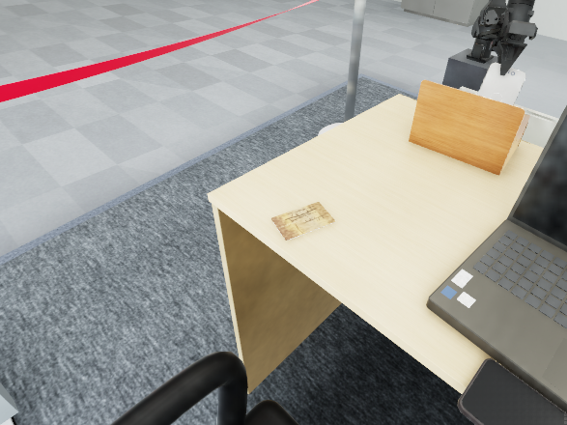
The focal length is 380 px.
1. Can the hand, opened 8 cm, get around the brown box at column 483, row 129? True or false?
False
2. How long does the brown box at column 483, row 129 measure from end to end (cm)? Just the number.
20.2
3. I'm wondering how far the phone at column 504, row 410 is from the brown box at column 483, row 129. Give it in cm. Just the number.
46.1
